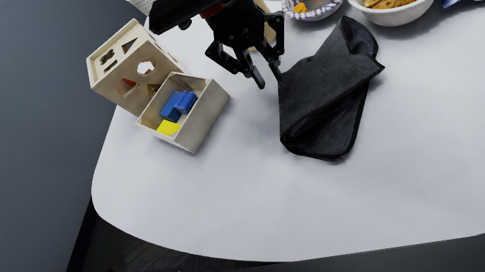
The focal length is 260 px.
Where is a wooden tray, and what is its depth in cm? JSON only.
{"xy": [208, 91], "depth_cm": 48.0}
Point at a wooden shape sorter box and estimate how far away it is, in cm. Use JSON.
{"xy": [106, 85], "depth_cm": 50.0}
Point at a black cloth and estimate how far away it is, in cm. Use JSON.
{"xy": [337, 106], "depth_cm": 39.2}
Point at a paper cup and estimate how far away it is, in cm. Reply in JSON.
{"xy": [145, 1], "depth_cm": 77.2}
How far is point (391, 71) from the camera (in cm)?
40.3
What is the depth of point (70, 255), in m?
1.393
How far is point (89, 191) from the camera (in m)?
1.584
